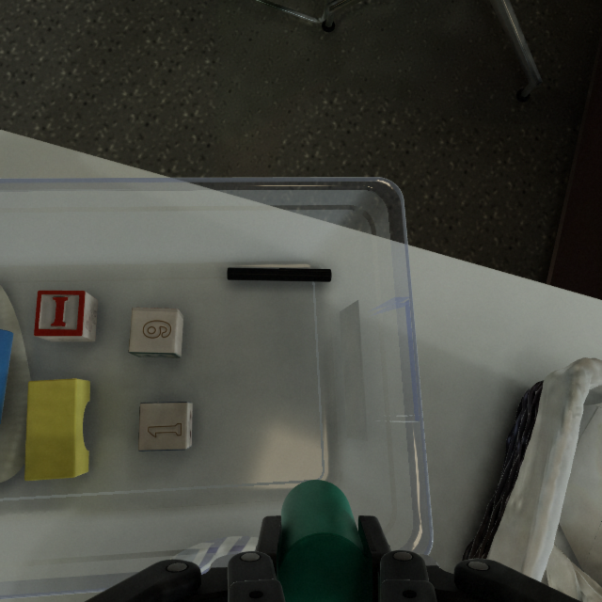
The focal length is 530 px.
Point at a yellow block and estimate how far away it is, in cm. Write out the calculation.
Location: (49, 401)
Edges: (56, 478), (58, 379)
Size in the image = sqrt((58 - 56)^2 + (478 - 379)^2) = 99 px
Real size ≈ 6.0 cm
Distance = focal length * real size / size in the image = 530 * 6.0 / 99 = 32.1 cm
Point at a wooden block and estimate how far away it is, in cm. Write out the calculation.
Location: (173, 431)
Edges: (139, 426), (191, 426)
Size in the image = 191 - 139 = 52 px
Real size ≈ 3.4 cm
Distance = focal length * real size / size in the image = 530 * 3.4 / 52 = 34.7 cm
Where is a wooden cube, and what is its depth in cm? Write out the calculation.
Location: (166, 332)
Edges: (130, 331), (182, 334)
Size in the image = sqrt((182 - 130)^2 + (334 - 331)^2) = 52 px
Real size ≈ 3.5 cm
Distance = focal length * real size / size in the image = 530 * 3.5 / 52 = 35.7 cm
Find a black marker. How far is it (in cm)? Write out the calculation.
Location: (322, 277)
Edges: (226, 273), (331, 275)
Size in the image = sqrt((331 - 226)^2 + (275 - 273)^2) = 105 px
Real size ≈ 7.5 cm
Distance = focal length * real size / size in the image = 530 * 7.5 / 105 = 37.9 cm
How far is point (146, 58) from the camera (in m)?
1.218
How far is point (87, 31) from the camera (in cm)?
121.8
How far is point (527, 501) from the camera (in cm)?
31.2
